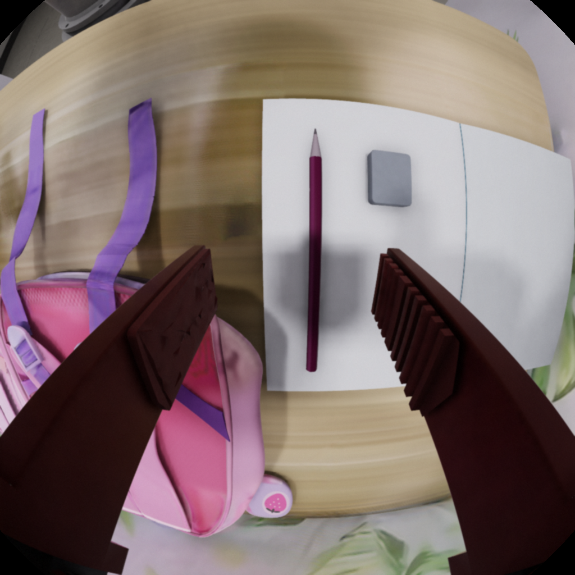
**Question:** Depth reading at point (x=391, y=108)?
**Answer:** Depth: 142 mm.

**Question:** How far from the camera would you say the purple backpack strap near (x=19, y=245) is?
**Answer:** Around 142 mm.

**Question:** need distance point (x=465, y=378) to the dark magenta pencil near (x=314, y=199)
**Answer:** About 139 mm.

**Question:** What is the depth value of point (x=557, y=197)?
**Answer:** It's about 134 mm away.

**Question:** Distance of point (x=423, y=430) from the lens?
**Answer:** I'd say 203 mm.

